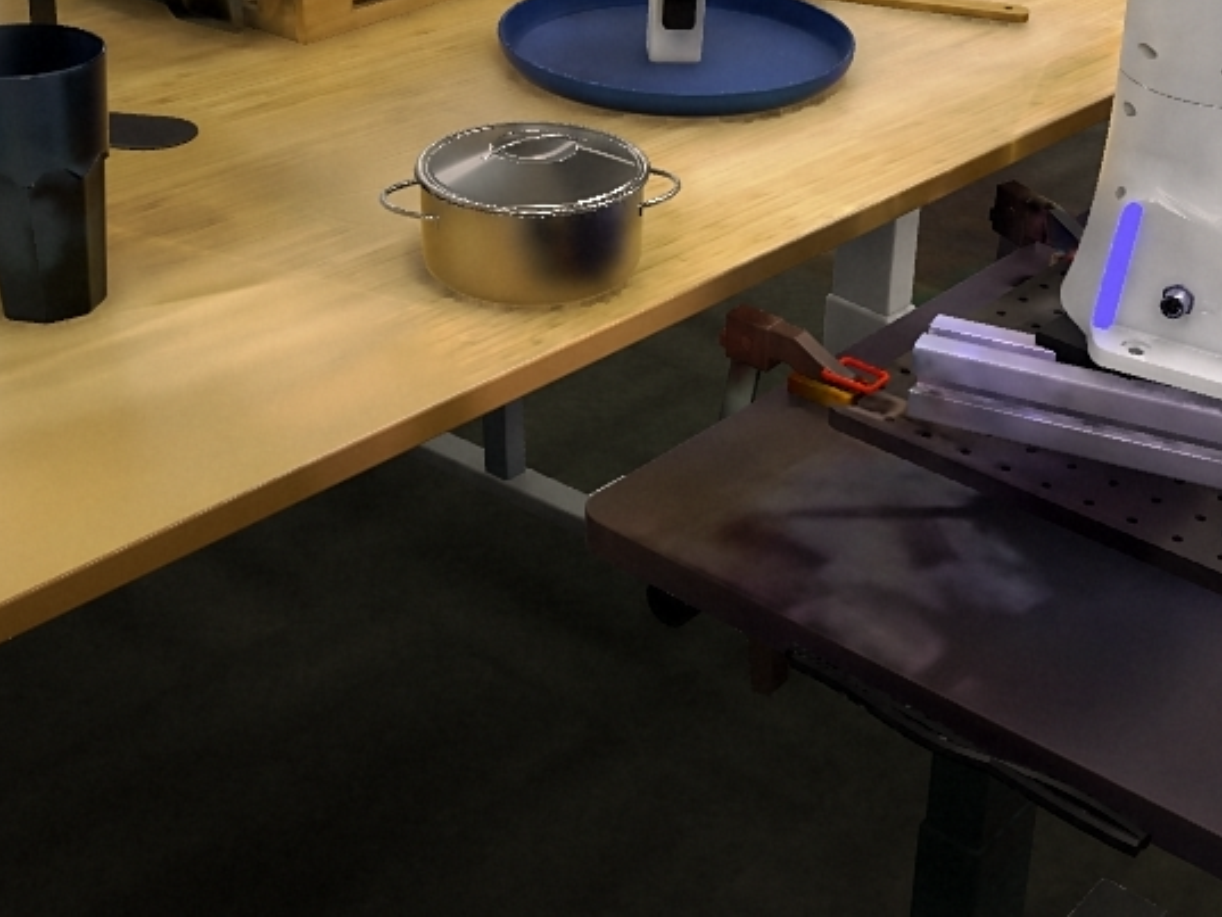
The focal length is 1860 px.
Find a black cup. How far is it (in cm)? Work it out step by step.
Position in the image: (12, 80)
Opposite edges: (15, 23), (27, 322)
Span in the image = √((27 - 15)² + (322 - 23)²) = 299 px
True span ≈ 14.4 cm
Depth = focal length · true span / span in the image = 1860 · 14.4 / 299 = 89.6 cm
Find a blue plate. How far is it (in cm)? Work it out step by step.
Position in the image: (752, 48)
Opposite edges: (498, 41), (852, 54)
Span in the image = √((852 - 498)² + (54 - 41)²) = 354 px
True span ≈ 24.5 cm
Depth = focal length · true span / span in the image = 1860 · 24.5 / 354 = 128.7 cm
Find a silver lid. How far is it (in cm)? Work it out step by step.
Position in the image: (474, 171)
Opposite edges: (414, 168), (650, 168)
Span in the image = 650 - 414 = 236 px
True span ≈ 12.0 cm
Depth = focal length · true span / span in the image = 1860 · 12.0 / 236 = 94.6 cm
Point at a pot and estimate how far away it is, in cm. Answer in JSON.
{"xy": [513, 271], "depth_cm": 92.9}
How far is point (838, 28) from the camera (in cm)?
132.9
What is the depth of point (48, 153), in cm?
85.0
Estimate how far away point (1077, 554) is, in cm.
93.5
